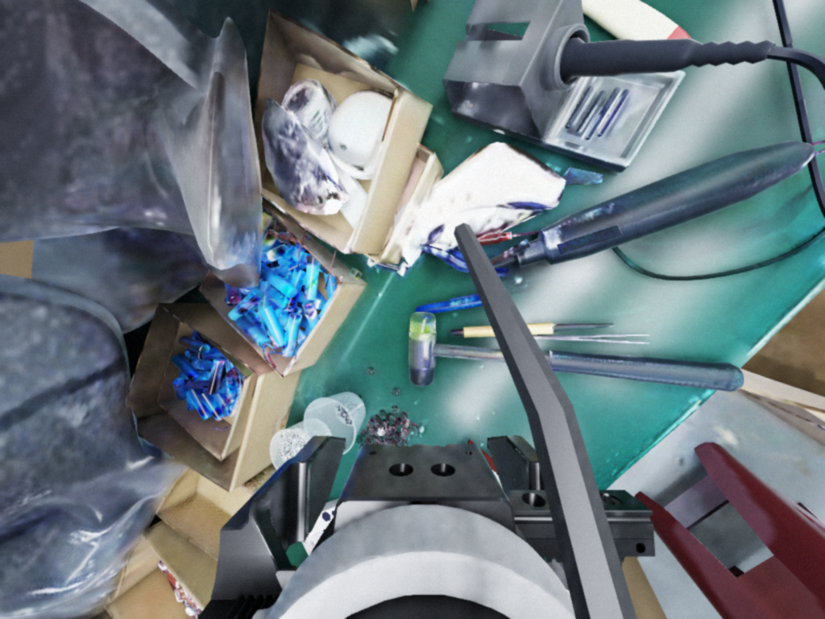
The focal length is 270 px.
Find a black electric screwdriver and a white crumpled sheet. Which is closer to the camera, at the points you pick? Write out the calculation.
Black electric screwdriver: at (579, 227), depth: about 22.5 cm
White crumpled sheet: at (490, 194), depth: about 26.6 cm
Comparison: 22.5 < 26.6
Answer: black electric screwdriver
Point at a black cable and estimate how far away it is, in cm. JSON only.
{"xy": [820, 235], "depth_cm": 20.8}
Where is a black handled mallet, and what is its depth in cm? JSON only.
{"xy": [705, 373], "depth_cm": 22.3}
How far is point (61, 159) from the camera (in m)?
0.19
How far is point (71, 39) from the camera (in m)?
0.17
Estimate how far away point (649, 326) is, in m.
0.25
